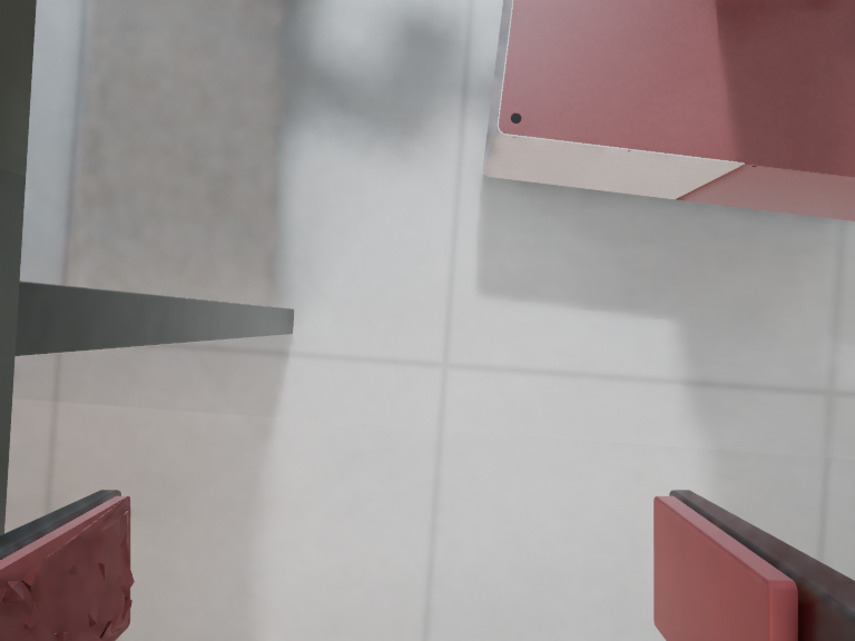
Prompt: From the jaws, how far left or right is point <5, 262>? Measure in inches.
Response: Left 5.4 in

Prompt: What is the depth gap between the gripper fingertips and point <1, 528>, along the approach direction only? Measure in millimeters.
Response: 141 mm

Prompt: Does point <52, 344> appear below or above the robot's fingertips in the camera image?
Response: Above

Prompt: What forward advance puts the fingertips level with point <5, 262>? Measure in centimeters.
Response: 13.3 cm

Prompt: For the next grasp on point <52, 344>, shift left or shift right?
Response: Left

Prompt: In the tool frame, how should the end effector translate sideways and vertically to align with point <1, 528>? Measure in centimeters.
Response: Left 14.3 cm, down 3.3 cm

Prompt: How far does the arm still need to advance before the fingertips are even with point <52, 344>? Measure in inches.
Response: 12.1 in

